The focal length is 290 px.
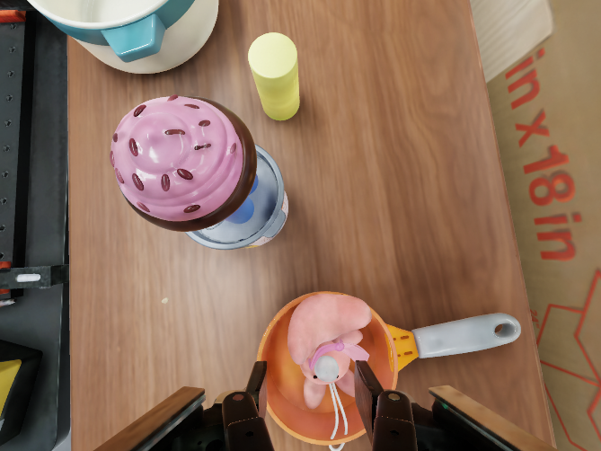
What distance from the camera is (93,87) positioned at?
0.232m

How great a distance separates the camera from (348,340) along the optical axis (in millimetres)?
183

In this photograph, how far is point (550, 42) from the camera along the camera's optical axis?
0.202 metres

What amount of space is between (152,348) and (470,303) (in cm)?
23.7

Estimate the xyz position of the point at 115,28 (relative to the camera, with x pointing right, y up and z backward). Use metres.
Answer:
(-0.116, 0.124, -0.173)

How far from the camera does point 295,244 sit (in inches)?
8.61

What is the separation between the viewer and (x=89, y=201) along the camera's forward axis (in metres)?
0.225

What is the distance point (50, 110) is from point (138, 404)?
28.7 centimetres

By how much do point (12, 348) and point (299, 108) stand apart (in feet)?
1.076

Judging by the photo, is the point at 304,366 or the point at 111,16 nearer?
the point at 304,366

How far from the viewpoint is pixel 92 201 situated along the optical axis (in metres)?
0.225

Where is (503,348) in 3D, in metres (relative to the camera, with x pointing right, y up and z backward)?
(0.146, -0.088, -0.210)

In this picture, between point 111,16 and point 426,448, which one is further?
point 111,16

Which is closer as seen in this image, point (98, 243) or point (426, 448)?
point (426, 448)

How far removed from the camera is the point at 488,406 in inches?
8.16

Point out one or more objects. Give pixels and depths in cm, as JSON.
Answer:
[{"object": "yellow cylinder", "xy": [274, 84], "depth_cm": 17.3}, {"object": "pink plush", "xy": [327, 317], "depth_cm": 16.8}, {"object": "pink toy cupcake", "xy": [208, 145], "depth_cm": 8.6}]

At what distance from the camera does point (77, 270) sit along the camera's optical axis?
0.221m

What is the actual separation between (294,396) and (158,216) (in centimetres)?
16.7
